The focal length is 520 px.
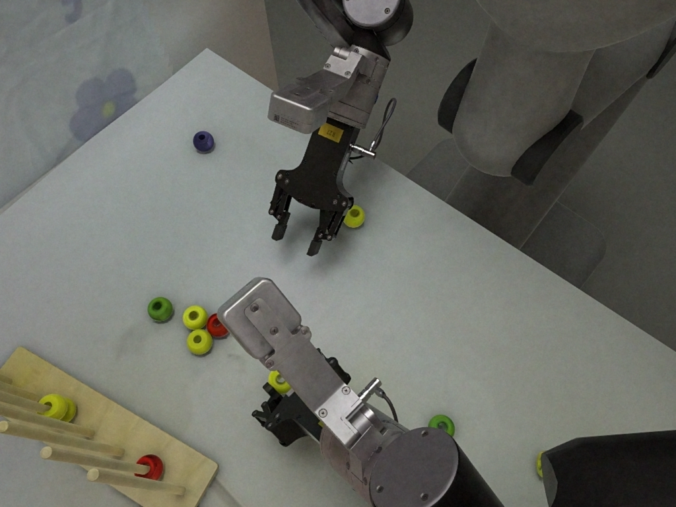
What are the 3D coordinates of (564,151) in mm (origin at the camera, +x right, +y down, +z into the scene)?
(289, -131, 672)

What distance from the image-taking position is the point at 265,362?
340 mm

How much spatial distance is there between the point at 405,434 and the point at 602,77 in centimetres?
55.8

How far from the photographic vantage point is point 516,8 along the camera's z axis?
43.0 centimetres

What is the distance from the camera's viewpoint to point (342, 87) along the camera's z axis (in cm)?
48.9

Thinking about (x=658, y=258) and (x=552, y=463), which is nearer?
(x=552, y=463)

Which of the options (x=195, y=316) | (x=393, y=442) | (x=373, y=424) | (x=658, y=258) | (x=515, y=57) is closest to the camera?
(x=393, y=442)

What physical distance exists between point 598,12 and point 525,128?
8.30 inches

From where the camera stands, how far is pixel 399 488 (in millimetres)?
292

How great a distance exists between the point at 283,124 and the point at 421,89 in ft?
4.577

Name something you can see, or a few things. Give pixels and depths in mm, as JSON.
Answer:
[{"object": "yellow bead", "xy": [198, 333], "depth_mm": 595}]

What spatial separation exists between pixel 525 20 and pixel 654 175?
1386mm

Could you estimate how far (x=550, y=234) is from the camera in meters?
1.190

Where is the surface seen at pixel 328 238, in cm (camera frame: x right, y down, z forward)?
(-1.1, -1.7, 58.3)

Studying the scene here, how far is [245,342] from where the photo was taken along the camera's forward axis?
338 millimetres

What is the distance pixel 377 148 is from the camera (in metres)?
1.630

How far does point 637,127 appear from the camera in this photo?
164.9cm

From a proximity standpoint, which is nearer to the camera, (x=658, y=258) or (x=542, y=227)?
(x=542, y=227)
